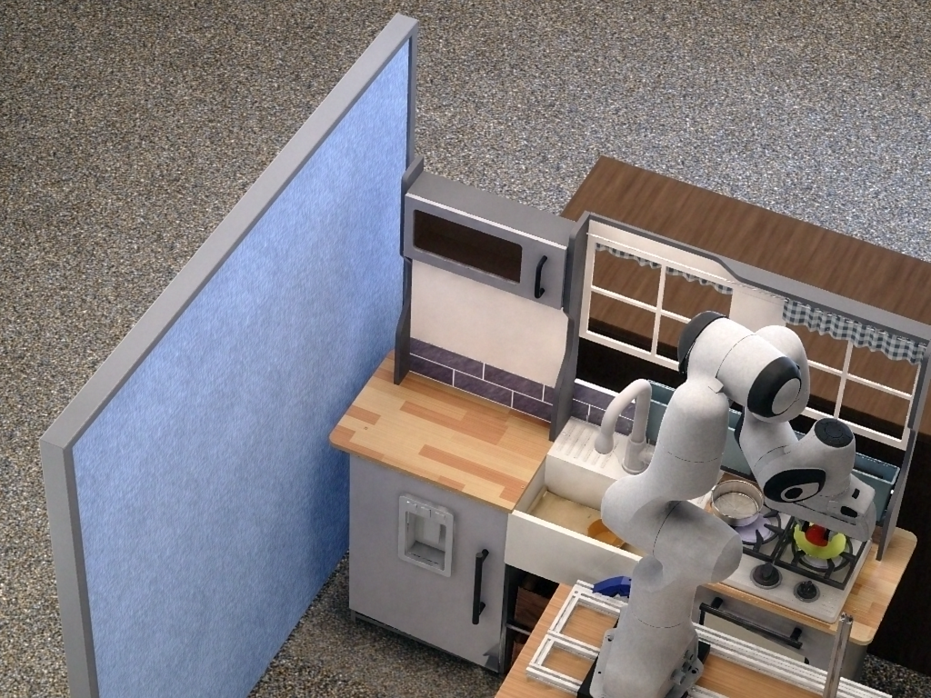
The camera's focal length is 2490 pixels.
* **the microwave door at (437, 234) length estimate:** 0.32 m.
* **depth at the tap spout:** 4.58 m.
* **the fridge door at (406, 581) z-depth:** 4.96 m.
